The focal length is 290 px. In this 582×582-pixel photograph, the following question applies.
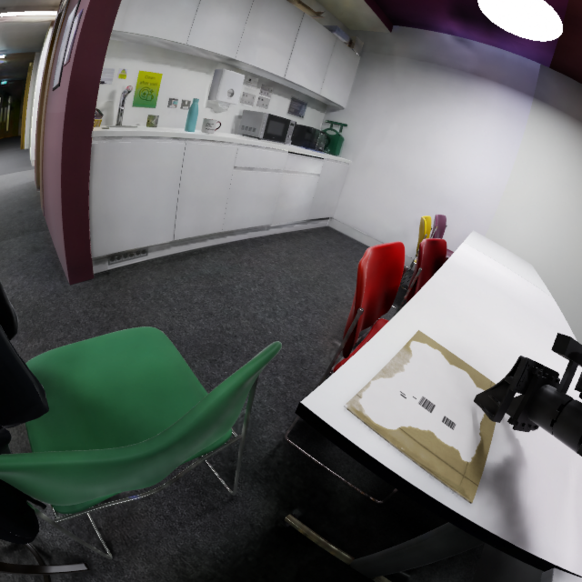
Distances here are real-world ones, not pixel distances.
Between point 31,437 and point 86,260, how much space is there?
4.518ft

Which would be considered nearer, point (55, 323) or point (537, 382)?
point (537, 382)

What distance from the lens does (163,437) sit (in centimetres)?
23.3

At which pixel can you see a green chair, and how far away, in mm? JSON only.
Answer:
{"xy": [118, 401], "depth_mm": 548}

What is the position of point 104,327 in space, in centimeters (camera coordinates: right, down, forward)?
(-94.5, 18.6, 124.3)

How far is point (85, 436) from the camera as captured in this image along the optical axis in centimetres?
44.6

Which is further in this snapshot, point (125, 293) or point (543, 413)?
point (125, 293)

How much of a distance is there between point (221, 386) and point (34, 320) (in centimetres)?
150.1

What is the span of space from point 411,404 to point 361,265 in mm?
393

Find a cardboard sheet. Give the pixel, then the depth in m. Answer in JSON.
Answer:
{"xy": [439, 425], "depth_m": 0.338}

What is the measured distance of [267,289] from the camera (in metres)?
1.96

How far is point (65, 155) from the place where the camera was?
3.390 ft

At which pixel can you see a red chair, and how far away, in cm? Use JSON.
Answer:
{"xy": [381, 284], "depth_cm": 99.2}

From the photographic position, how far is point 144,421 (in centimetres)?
53.8

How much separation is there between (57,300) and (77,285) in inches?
7.41

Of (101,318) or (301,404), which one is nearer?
(301,404)

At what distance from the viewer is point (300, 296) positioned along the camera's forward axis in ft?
6.56

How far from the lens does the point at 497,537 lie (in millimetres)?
189

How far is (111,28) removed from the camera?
0.80 meters

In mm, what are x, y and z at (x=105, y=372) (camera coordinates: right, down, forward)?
(-452, 199, 587)
